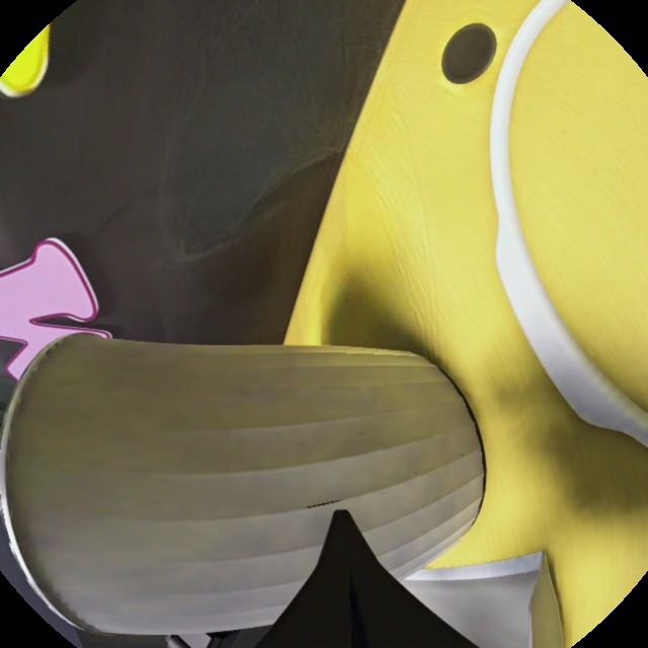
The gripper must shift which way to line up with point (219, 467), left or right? left
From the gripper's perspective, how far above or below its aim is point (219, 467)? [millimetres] 12 up
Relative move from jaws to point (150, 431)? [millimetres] 76 to the left, then 24 up, then 15 forward
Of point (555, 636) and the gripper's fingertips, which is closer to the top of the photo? the gripper's fingertips
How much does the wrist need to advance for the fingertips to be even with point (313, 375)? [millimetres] 69
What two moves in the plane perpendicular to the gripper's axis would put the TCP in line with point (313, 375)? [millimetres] 11 to the left, then 30 up
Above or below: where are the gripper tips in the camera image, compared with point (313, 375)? below
